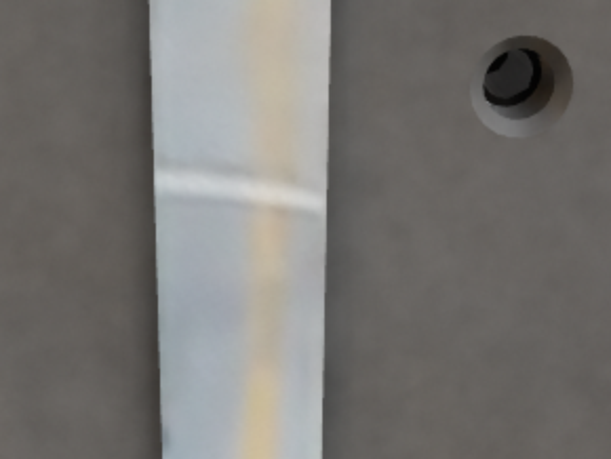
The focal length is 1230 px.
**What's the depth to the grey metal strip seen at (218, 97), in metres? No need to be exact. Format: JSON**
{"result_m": 0.15}

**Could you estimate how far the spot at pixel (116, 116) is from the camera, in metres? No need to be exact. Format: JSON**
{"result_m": 0.15}

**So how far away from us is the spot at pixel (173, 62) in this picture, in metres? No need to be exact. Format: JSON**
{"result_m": 0.15}

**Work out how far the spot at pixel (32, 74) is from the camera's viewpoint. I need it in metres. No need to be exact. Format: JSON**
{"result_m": 0.15}

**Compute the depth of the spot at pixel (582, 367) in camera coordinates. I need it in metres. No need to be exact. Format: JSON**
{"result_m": 0.17}

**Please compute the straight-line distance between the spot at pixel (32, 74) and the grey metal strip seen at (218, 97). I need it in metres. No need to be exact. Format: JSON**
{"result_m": 0.02}

